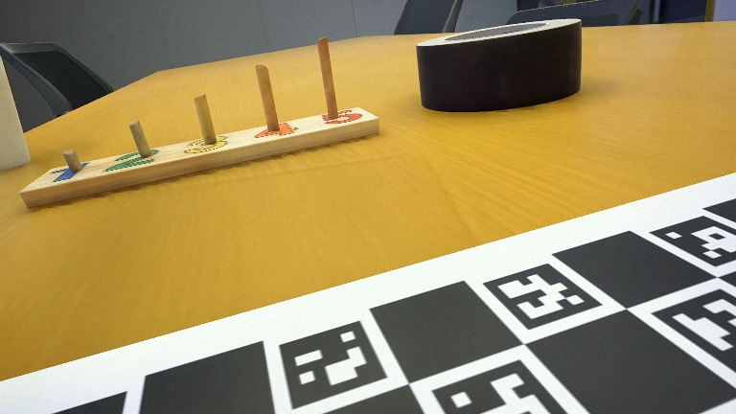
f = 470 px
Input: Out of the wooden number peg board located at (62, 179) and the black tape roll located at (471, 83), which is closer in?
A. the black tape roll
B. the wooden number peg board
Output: B
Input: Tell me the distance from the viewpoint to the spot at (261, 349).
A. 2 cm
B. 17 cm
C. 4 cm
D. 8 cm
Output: D
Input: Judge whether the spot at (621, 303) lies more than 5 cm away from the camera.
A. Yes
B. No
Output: A
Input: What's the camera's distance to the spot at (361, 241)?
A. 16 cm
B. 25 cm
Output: A
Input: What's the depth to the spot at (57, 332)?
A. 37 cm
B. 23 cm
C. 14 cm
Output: C
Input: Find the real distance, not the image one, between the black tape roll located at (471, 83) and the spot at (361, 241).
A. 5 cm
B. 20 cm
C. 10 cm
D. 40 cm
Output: B
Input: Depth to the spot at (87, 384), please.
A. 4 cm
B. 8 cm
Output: B
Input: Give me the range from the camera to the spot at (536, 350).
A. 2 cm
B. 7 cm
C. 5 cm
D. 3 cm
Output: B
